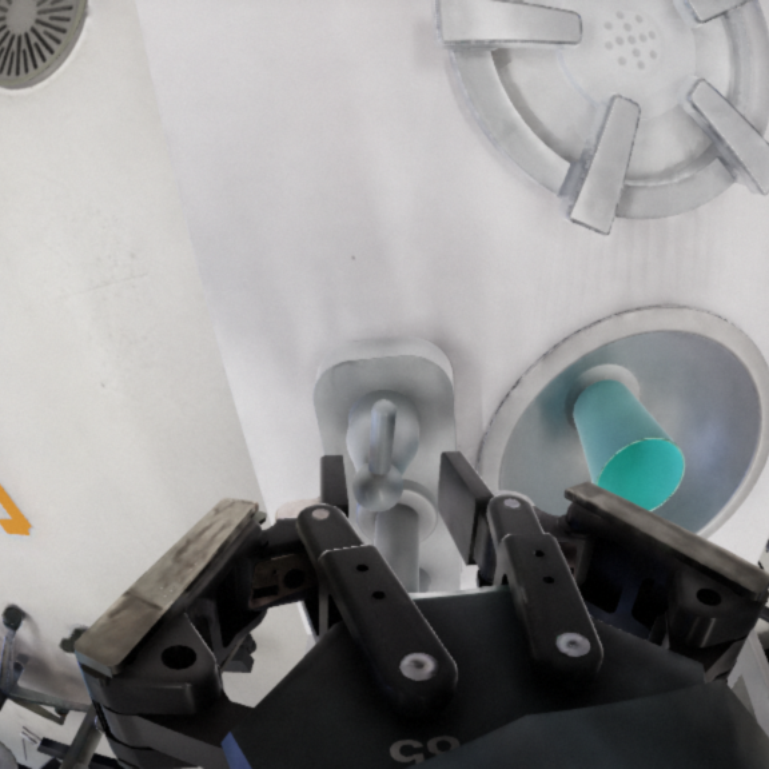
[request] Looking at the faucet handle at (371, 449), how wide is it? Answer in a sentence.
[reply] I'd estimate 0.026 metres.
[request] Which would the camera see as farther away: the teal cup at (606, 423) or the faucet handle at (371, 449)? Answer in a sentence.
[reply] The teal cup lies farther out.
